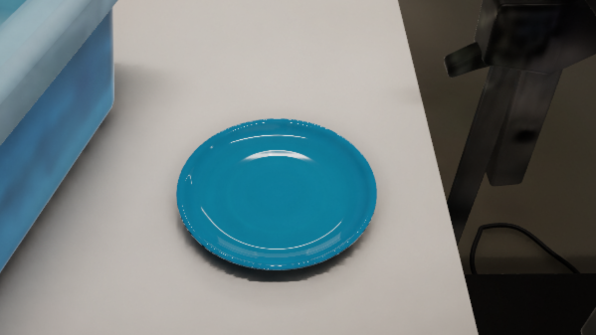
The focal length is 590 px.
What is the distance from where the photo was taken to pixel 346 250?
28.1 cm

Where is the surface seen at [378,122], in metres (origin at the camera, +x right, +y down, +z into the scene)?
(0.047, -0.026, 0.343)

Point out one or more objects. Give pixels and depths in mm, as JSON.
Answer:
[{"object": "blue plate", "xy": [246, 212], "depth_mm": 290}]

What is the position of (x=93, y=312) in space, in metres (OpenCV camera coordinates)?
(-0.089, 0.063, 0.255)

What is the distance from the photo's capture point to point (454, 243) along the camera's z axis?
0.28 m

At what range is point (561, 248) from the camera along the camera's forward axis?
109.0 cm

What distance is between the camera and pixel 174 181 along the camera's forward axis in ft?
1.01

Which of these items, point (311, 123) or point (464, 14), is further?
point (464, 14)

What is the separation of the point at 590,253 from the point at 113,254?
3.371ft

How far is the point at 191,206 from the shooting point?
0.29 m

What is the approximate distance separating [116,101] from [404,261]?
19.4 cm

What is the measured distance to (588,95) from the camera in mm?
1397

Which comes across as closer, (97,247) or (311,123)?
(97,247)

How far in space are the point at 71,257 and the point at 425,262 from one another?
0.544 ft

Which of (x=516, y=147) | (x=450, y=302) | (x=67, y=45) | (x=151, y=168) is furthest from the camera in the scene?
(x=516, y=147)

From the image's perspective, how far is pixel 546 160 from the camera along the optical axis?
124.6 centimetres

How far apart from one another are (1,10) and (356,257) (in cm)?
23.7

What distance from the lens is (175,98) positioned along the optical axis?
0.35 m
